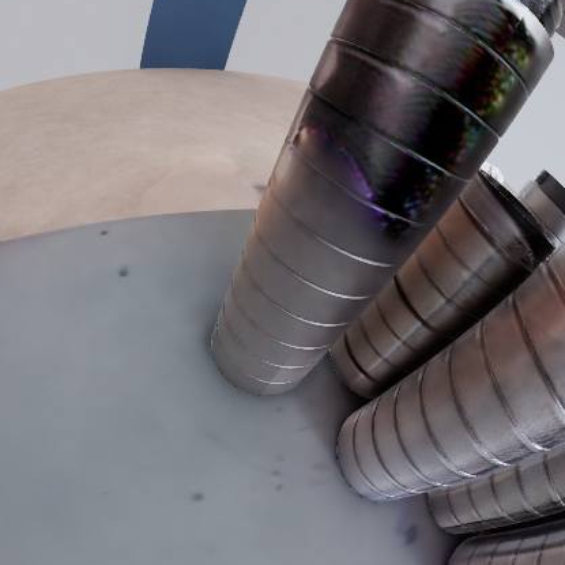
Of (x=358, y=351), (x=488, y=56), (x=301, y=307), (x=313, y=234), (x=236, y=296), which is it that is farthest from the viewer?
(x=358, y=351)

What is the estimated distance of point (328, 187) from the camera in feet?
0.314

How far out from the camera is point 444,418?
0.363 feet

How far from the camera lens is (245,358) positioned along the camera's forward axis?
6.43 inches

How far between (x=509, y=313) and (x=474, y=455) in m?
0.059

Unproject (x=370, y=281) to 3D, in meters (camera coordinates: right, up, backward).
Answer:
(0.034, 0.001, -0.118)

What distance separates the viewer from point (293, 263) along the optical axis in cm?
11.7

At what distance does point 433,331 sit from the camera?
6.27 inches

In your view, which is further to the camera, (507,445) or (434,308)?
(434,308)

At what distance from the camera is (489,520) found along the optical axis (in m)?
0.128

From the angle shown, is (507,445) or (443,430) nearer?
(507,445)

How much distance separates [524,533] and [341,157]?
23.6 cm

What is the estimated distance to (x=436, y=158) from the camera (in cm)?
8.0

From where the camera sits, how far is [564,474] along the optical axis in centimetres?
9.4

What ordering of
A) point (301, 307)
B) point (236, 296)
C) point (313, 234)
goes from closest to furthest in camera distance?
point (313, 234) → point (301, 307) → point (236, 296)

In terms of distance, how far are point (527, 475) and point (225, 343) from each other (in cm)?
19.1

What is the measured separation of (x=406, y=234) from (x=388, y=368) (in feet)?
0.373

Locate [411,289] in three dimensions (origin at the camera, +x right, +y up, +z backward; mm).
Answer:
(70, -2, -162)

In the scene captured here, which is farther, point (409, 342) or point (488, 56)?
point (409, 342)

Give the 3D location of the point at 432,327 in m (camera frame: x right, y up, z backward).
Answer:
(0.082, -0.022, -0.159)

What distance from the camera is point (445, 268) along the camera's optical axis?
0.471 feet

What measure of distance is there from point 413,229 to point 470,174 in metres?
0.028

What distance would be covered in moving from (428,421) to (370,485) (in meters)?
0.064
